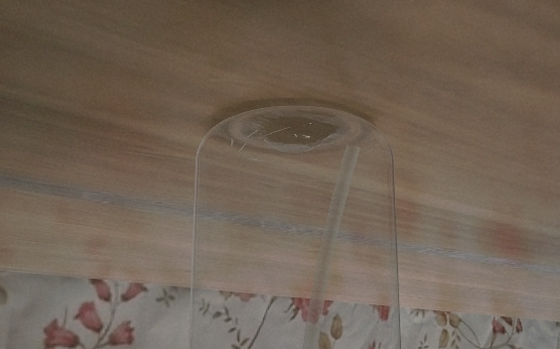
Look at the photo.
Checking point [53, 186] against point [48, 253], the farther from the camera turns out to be point [48, 253].
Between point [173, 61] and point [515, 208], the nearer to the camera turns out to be point [173, 61].
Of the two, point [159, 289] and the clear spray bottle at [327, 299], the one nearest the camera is the clear spray bottle at [327, 299].
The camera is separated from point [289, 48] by 16 centimeters.
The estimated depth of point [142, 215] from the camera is 34 centimeters.
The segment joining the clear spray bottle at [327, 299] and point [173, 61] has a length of 7 centimeters.
